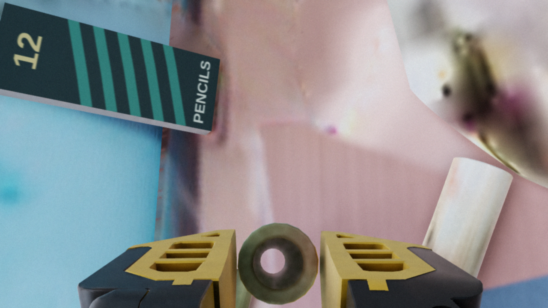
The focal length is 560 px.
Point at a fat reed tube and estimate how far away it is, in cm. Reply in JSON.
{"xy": [459, 239], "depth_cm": 27.0}
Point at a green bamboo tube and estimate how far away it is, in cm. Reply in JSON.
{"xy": [297, 268], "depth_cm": 17.6}
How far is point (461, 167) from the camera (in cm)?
27.8
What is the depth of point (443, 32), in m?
0.338
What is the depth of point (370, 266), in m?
0.124
